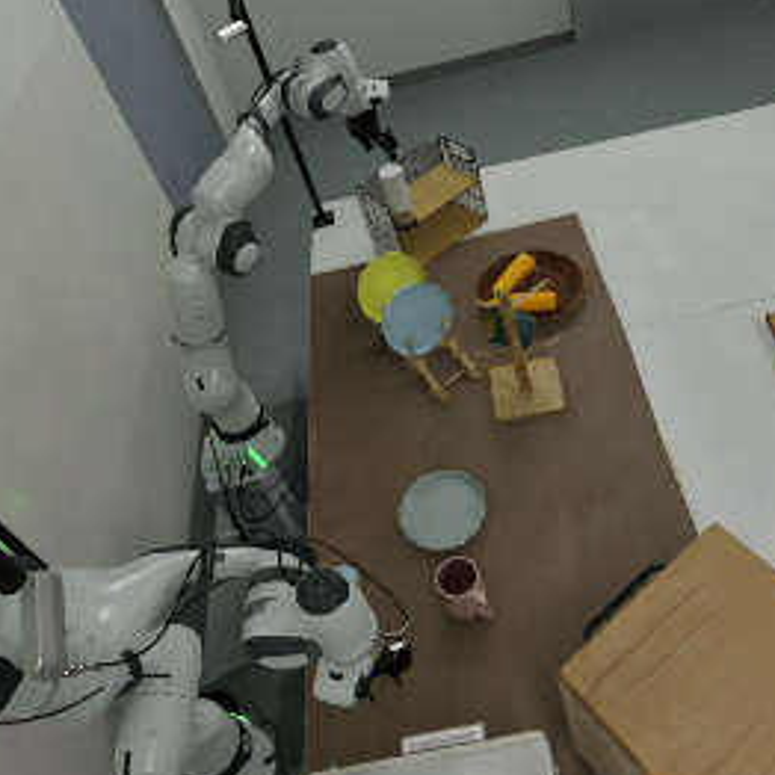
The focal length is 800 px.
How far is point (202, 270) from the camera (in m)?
1.682
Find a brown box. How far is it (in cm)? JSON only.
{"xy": [758, 743], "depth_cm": 99.7}
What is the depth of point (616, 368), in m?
1.884
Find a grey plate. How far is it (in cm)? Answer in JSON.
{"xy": [436, 516], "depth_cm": 168.8}
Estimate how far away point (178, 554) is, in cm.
114.2
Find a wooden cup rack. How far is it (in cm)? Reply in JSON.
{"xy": [519, 386], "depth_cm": 188.8}
